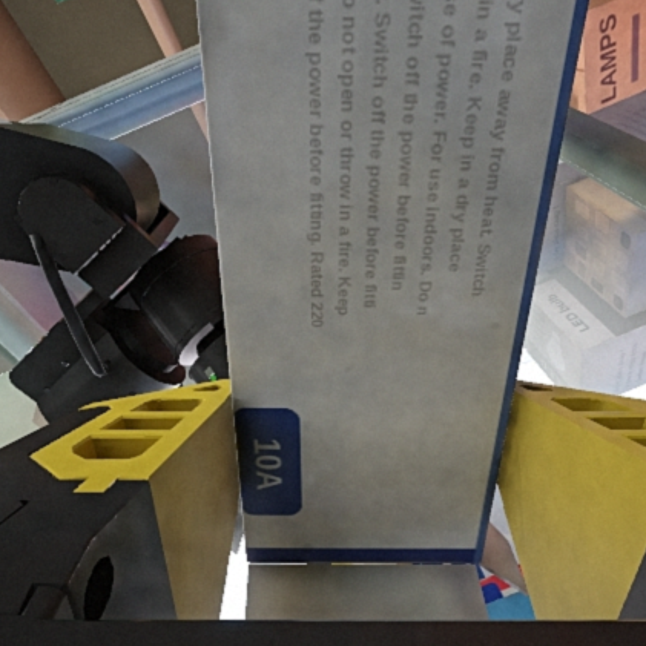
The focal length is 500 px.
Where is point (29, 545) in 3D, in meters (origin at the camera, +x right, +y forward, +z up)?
(-0.027, 0.046, -0.020)

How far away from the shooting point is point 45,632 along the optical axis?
0.039 m

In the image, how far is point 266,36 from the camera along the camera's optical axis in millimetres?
75

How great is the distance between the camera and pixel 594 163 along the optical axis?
6.91 inches

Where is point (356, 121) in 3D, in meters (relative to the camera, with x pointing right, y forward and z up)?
(0.005, 0.080, 0.032)

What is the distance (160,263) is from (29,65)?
1728mm

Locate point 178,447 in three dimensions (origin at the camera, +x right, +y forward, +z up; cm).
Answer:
(-2.0, 7.1, -1.8)

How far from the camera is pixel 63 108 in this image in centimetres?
31.5

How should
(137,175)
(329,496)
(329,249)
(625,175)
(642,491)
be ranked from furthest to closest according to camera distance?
1. (137,175)
2. (625,175)
3. (329,496)
4. (329,249)
5. (642,491)

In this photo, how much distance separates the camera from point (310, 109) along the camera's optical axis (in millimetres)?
79

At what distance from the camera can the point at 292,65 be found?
0.077 m

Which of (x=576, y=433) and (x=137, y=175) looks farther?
(x=137, y=175)

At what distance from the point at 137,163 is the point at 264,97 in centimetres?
20.8

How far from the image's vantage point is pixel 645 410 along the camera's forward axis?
9.0 centimetres

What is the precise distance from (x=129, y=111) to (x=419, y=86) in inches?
11.72

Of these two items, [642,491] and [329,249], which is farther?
[329,249]

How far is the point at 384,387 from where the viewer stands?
10.1 centimetres

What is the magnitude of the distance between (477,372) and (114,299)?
8.87 inches

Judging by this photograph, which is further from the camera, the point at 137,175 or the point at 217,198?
the point at 137,175

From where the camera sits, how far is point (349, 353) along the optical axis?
0.321 feet

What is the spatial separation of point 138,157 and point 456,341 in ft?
0.775

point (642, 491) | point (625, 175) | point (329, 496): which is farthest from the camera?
point (625, 175)

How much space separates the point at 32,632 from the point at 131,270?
0.207 meters
